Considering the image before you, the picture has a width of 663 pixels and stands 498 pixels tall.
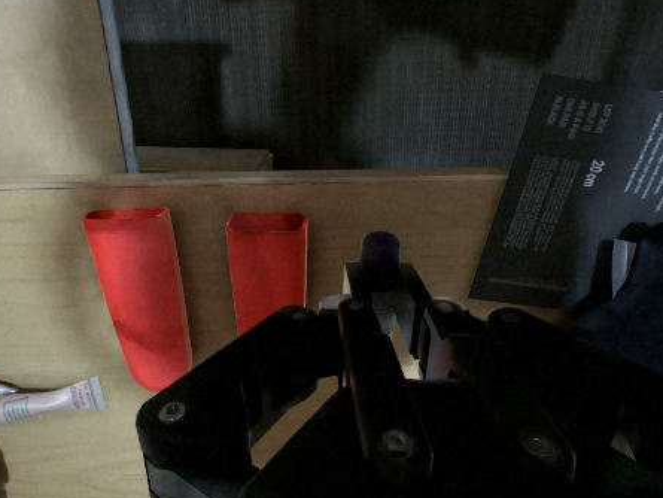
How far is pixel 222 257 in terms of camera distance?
22.4 centimetres

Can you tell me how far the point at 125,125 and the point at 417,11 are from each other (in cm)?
79.9

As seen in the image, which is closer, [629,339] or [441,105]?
[629,339]

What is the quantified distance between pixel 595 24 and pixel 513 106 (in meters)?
0.224

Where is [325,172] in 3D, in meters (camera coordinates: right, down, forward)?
(-0.004, -0.044, 0.224)

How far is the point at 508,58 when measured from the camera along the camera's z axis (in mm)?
895

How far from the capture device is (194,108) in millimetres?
897

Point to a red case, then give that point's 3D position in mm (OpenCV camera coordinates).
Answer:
(113, 237), at (-113, -6, 196)

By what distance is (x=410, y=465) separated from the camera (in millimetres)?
65

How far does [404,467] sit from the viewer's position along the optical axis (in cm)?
6.5

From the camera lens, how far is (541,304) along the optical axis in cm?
24.3

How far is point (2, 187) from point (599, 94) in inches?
12.37

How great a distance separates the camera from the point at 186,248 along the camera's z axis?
0.221m

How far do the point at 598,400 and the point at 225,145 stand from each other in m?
0.934

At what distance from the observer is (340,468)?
0.072 metres

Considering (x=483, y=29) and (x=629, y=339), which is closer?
(x=629, y=339)

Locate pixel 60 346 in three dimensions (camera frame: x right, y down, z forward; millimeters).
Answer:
(-175, 63, 242)
